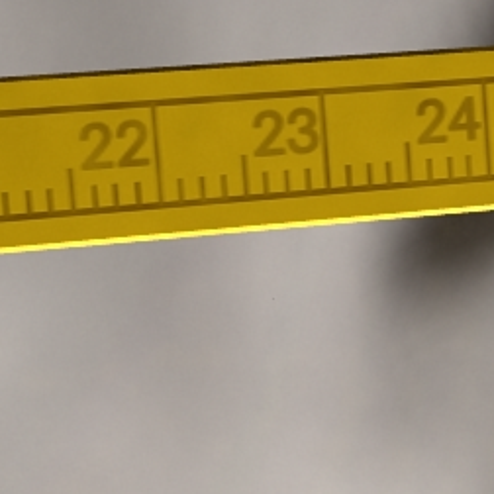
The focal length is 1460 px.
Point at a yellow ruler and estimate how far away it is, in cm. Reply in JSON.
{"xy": [155, 155], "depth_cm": 21.4}
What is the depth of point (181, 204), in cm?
21.6
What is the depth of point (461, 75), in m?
0.22
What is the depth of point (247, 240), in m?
0.39
